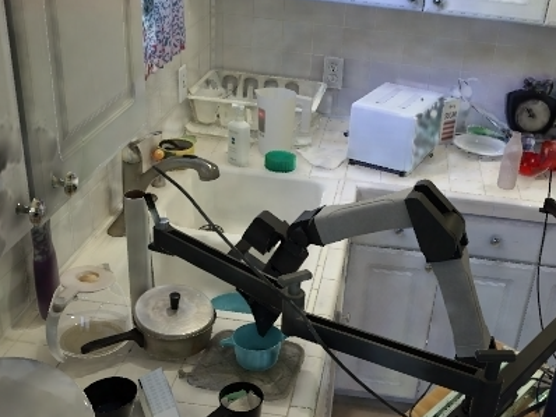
[request] Find the depth of the teal cup located at (x=245, y=336). Measure in metres. Return JSON.
[reply] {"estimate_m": 1.45}
[request] How far away from the viewer does the cabinet door located at (x=74, y=87) sit, in metres? Return JSON.
[reply] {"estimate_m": 0.94}
[request] Is the camera more than 1 m away from point (x=215, y=216)? Return JSON.
[reply] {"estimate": true}
